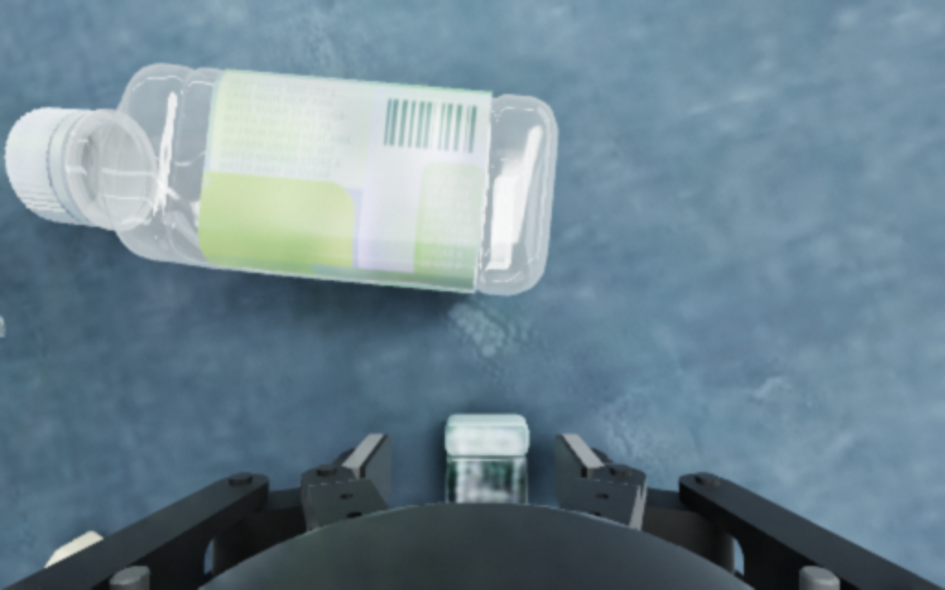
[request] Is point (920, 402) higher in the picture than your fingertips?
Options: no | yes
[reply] yes
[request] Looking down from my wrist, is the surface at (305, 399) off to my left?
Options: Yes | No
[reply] Yes
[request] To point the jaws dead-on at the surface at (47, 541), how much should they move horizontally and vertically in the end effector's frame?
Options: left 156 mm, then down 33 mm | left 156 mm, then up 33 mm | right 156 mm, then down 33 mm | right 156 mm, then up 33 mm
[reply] left 156 mm, then down 33 mm
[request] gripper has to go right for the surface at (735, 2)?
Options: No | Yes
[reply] Yes
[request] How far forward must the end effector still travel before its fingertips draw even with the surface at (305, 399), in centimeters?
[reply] 1.9 cm
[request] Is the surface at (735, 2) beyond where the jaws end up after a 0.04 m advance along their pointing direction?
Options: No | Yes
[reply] No
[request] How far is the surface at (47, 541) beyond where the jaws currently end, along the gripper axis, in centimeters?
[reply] 2.0 cm
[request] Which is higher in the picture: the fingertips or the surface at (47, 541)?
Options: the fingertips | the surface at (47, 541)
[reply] the fingertips
